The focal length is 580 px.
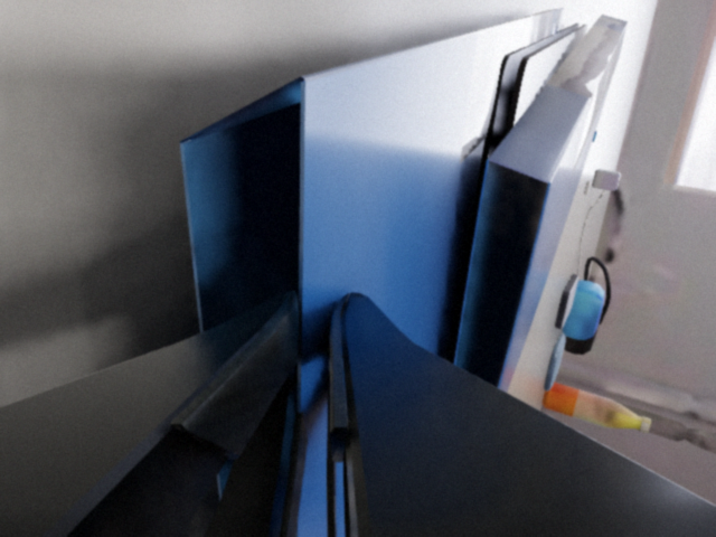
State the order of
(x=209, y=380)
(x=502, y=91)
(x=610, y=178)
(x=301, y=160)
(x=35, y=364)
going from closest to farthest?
(x=209, y=380) → (x=301, y=160) → (x=35, y=364) → (x=502, y=91) → (x=610, y=178)

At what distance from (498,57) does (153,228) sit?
0.372 ft

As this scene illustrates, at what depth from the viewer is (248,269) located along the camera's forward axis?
0.100 metres

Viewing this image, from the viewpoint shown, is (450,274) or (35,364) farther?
(450,274)

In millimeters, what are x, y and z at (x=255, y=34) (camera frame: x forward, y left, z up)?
(122, 22, 49)

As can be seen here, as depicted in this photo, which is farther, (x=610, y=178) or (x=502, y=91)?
(x=610, y=178)

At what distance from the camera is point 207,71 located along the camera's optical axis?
112 millimetres

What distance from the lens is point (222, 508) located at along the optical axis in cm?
8.0

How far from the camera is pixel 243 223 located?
3.77 inches

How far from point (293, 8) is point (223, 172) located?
63 mm

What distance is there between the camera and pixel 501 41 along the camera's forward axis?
170 millimetres

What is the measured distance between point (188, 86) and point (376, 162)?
4.0 centimetres

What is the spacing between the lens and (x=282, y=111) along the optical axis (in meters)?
0.100

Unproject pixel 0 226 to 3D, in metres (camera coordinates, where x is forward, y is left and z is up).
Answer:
(0.082, 0.051, 0.006)

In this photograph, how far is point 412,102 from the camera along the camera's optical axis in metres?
0.106

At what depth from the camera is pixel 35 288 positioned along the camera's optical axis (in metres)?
0.089

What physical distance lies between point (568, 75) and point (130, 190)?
0.196 meters
